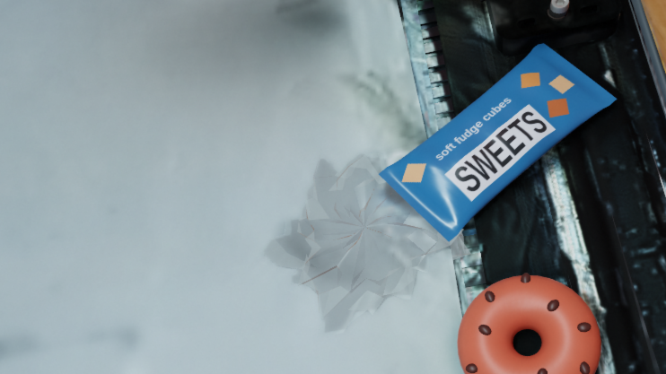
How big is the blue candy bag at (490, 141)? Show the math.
Actual span ≈ 12.8 cm
Opposite edges: (413, 207), (577, 68)
Span in the image = √((577 − 413)² + (207 − 68)²) = 215 px
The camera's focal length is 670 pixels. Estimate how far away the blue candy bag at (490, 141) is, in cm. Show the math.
Depth = focal length × actual span / span in the image = 670 × 12.8 / 215 = 39.9 cm
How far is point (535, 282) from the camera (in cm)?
33.3
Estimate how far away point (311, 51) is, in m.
0.427
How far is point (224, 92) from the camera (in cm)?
42.8
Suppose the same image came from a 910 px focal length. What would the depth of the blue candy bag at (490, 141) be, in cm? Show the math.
Depth = focal length × actual span / span in the image = 910 × 12.8 / 215 = 54.2 cm
